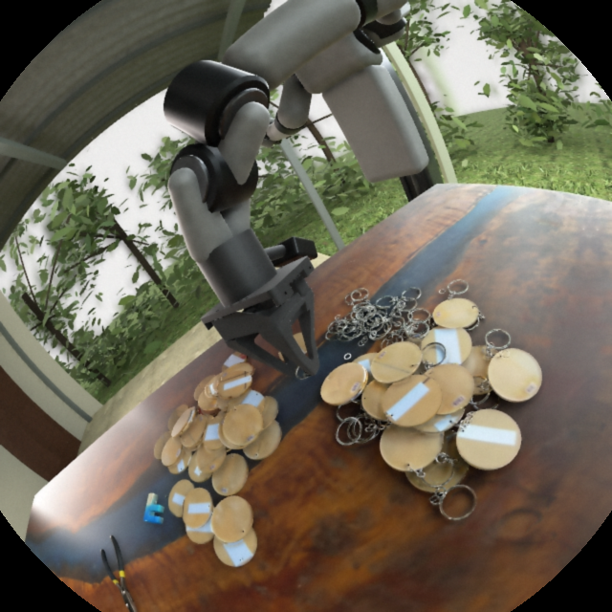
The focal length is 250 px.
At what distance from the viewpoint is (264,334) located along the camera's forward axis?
0.193 m

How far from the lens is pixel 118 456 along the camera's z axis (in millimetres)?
329

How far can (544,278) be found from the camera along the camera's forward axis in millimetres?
193

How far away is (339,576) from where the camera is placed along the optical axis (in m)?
0.103

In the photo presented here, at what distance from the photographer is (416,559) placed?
93mm

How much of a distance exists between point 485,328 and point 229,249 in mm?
243

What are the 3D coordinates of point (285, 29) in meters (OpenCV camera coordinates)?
(-0.014, -0.194, 0.100)

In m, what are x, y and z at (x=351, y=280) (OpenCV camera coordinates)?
(0.072, -0.040, 0.397)

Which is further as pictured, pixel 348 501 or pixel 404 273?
pixel 404 273

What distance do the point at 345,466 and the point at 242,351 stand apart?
0.137 meters

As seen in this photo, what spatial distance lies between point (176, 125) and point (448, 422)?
299 mm

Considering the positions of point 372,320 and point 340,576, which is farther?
point 372,320

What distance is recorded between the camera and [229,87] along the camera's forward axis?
0.108m

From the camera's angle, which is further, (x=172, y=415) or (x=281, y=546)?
(x=172, y=415)

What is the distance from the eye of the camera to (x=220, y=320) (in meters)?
0.210

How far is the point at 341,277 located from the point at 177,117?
340mm

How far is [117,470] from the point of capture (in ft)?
0.973
